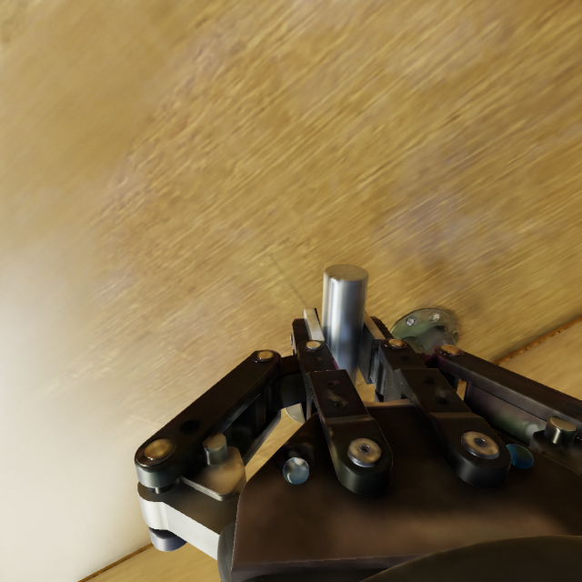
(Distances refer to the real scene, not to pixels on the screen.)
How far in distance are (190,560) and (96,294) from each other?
0.727 ft

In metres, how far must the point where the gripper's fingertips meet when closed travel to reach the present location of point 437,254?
0.077

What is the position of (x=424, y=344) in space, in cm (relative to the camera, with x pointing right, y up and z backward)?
(8.4, -3.3, -20.5)

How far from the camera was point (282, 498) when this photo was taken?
6.6 cm

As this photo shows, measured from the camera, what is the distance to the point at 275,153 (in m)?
0.159

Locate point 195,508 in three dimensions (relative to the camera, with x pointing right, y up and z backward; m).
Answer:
(-0.021, -0.048, -0.073)

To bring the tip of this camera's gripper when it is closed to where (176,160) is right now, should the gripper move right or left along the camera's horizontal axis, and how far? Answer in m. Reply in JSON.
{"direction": "left", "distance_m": 0.077}

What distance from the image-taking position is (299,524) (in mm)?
61

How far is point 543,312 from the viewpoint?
21.3 centimetres

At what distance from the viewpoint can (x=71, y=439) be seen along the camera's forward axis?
0.767 feet

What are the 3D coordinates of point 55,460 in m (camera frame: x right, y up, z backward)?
(-0.174, -0.125, -0.242)

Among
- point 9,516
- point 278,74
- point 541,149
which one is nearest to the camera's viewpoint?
point 278,74

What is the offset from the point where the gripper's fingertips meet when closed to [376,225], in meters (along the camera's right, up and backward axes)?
(0.025, 0.054, -0.009)

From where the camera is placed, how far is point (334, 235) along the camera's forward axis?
180mm

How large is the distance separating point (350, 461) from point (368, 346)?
0.076m

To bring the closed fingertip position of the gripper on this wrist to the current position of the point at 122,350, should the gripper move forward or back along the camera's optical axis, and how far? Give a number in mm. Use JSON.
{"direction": "forward", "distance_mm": 33}

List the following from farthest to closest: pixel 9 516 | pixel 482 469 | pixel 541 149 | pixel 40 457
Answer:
pixel 9 516, pixel 40 457, pixel 541 149, pixel 482 469

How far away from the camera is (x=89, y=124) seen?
148 millimetres

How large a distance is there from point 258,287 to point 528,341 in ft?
0.615

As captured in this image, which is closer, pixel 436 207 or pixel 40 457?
pixel 436 207

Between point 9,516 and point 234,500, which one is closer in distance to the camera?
point 234,500

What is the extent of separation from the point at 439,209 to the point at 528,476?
14.0cm

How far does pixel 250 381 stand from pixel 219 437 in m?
0.022

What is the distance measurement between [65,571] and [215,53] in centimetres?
44.1

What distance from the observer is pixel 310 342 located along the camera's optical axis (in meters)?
0.124

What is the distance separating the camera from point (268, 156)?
0.524 ft

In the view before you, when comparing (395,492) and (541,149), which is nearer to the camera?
(395,492)
